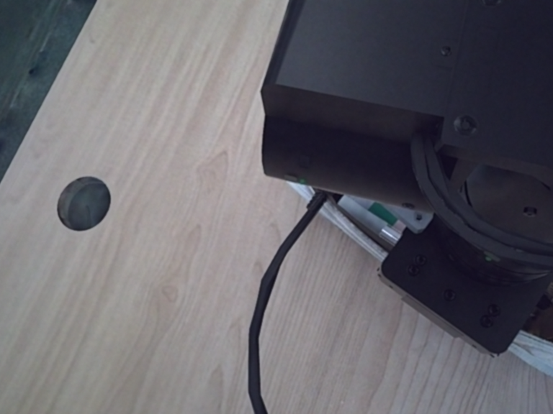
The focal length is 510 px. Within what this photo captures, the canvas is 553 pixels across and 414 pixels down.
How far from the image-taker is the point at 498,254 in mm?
125

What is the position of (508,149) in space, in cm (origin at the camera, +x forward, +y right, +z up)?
(12.3, 5.6, 1.4)

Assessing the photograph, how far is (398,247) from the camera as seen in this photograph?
0.242 meters

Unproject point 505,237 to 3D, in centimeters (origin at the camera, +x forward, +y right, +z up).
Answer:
(12.5, 5.6, -0.7)

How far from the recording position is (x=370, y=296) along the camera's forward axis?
1.236ft

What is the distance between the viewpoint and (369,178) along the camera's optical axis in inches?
6.23

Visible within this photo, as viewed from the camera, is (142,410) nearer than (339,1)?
No

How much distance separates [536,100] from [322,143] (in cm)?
5.7

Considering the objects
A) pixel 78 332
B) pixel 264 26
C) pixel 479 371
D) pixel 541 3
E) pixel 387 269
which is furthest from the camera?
pixel 264 26

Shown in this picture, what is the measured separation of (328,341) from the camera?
37.1cm

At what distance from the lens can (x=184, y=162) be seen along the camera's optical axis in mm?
431

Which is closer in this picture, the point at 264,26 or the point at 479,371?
the point at 479,371

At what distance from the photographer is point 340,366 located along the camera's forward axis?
0.365 m

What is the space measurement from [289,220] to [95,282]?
0.544ft

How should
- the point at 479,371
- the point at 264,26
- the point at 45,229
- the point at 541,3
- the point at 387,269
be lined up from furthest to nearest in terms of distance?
the point at 264,26 → the point at 45,229 → the point at 479,371 → the point at 387,269 → the point at 541,3

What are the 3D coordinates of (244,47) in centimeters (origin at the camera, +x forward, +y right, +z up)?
(45.7, -2.9, 14.3)

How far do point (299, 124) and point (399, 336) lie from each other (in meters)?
0.256

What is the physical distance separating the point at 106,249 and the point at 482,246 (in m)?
0.349

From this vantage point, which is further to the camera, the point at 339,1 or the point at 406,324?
the point at 406,324

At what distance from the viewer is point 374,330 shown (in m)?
0.369

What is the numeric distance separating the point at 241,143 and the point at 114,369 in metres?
0.206

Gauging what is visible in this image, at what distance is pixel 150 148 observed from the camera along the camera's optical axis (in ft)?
1.444

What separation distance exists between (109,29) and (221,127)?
6.33 inches
